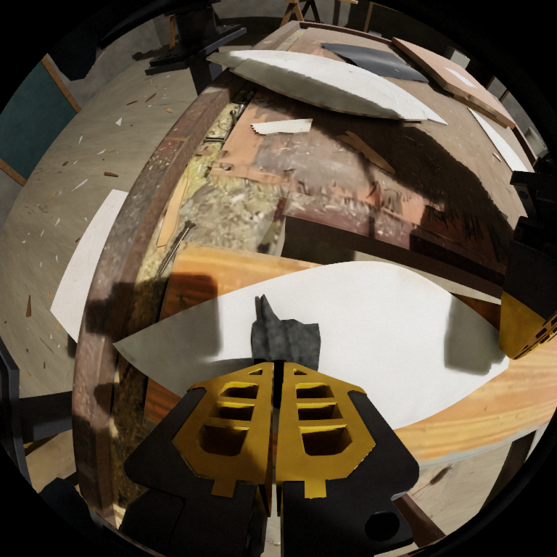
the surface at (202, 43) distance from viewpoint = 18.4 centimetres
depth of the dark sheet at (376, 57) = 20.7 centimetres
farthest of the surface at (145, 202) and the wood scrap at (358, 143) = the wood scrap at (358, 143)
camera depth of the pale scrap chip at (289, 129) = 14.4 centimetres
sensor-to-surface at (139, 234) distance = 11.7 centimetres
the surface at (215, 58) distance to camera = 16.6 centimetres
